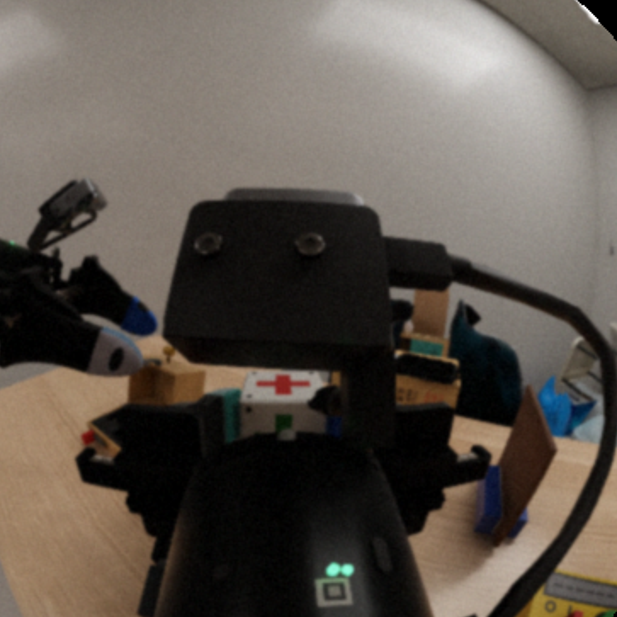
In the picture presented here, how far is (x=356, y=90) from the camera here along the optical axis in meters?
0.814

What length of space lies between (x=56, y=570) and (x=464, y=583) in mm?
367

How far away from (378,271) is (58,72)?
1149 millimetres

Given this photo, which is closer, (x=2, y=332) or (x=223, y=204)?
(x=223, y=204)

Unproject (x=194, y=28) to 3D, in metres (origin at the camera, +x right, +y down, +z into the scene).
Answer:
(-0.314, -0.876, 0.615)

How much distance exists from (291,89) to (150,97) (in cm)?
41.2

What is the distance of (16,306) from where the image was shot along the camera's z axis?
110mm

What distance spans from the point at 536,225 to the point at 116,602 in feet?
5.884

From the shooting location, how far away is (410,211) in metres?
0.961

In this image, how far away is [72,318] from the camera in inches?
5.30

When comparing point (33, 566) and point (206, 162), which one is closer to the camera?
point (33, 566)

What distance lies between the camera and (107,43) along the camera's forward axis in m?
0.539

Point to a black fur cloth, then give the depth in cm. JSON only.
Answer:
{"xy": [425, 364], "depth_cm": 37.9}

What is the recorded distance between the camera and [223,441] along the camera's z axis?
5.64 inches

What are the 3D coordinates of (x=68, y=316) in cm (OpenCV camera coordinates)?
(-13.3, 0.3, 13.3)

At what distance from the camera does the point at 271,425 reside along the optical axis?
0.505 ft

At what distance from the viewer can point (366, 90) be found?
82.3cm

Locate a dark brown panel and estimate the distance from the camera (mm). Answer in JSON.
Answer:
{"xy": [512, 519], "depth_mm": 184}

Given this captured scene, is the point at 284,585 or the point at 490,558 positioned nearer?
the point at 284,585
